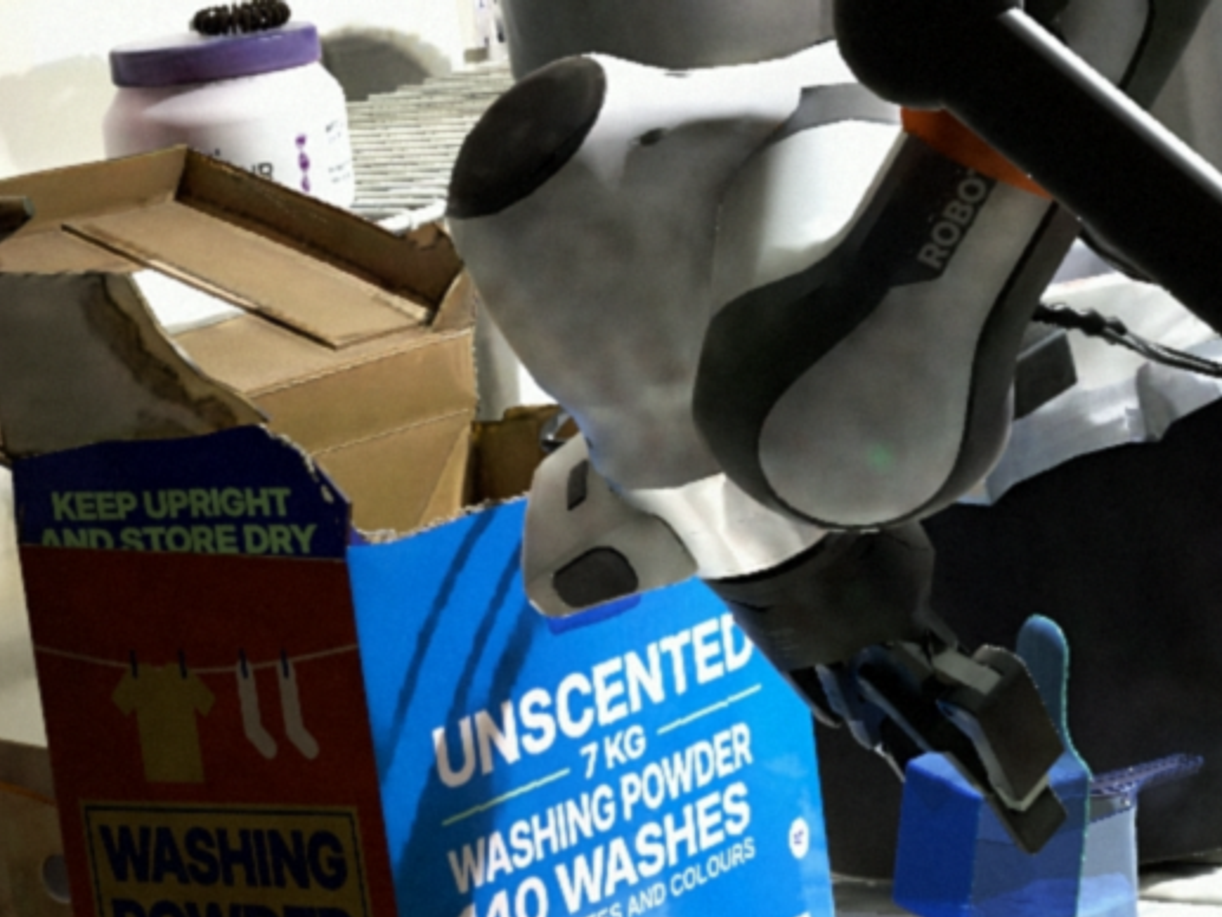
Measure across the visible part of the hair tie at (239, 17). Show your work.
Actual span ~ 4.2 cm
Endpoints: (193, 23), (290, 11)
Span in pixels = sqrt((290 - 193)**2 + (23 - 11)**2) = 98 px
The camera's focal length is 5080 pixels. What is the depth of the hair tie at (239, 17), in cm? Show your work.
Distance = focal length * actual span / span in pixels = 5080 * 4.2 / 98 = 217.7 cm
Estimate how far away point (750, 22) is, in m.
2.508
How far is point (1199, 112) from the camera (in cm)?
299.7
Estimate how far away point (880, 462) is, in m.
1.577
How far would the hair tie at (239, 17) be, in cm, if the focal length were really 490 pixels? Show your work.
Distance = focal length * actual span / span in pixels = 490 * 4.2 / 98 = 21.0 cm
